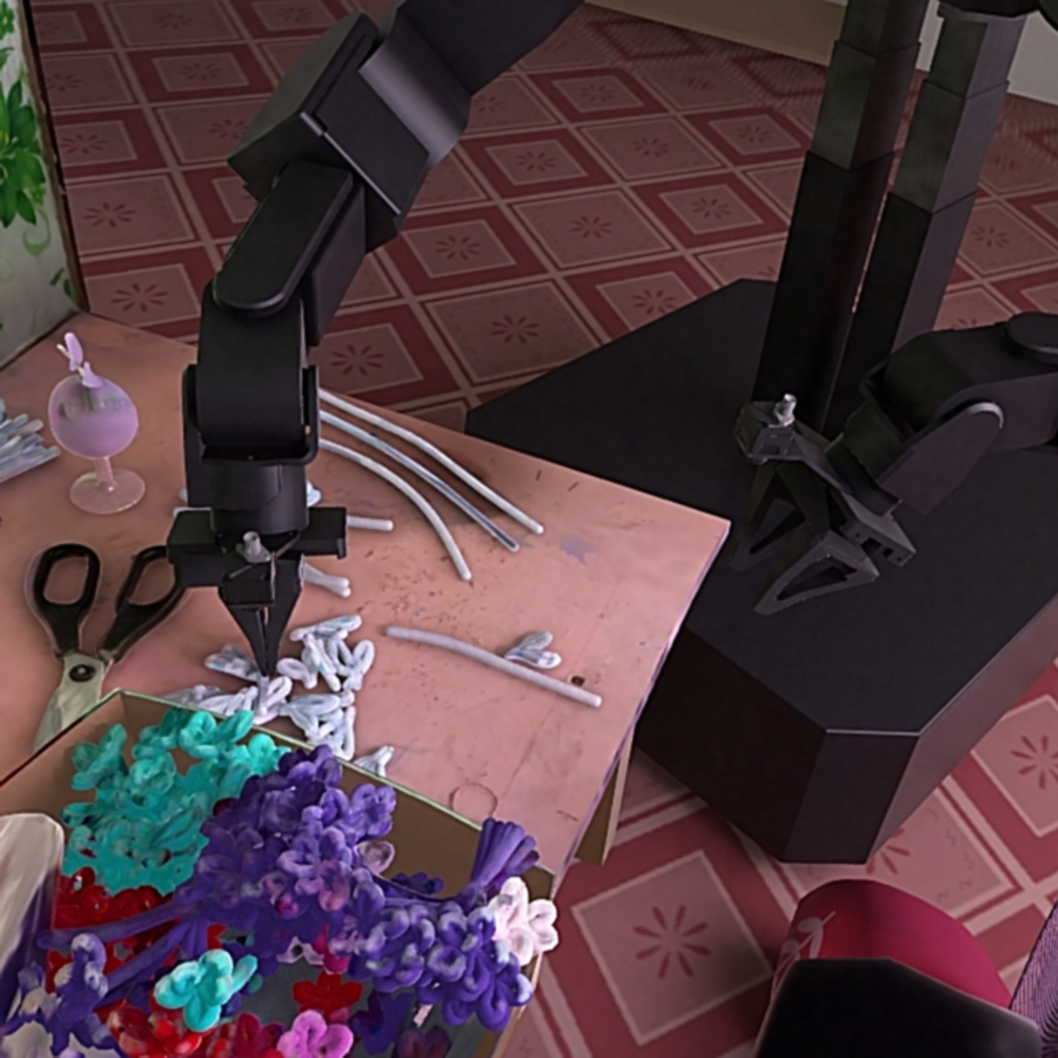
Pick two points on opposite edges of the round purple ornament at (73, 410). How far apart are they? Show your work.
True size: about 5.0 cm
Opposite edges: (52, 430), (108, 380)
Size in pixels = sqrt((108 - 52)^2 + (430 - 380)^2) = 75 px
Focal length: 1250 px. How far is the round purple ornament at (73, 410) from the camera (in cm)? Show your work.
Distance = focal length * true size / size in pixels = 1250 * 5.0 / 75 = 83.3 cm
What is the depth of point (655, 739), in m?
1.29
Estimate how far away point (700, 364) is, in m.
1.50
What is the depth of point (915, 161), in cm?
110.2
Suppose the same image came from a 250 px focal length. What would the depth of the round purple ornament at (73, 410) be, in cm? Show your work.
Distance = focal length * true size / size in pixels = 250 * 5.0 / 75 = 16.7 cm
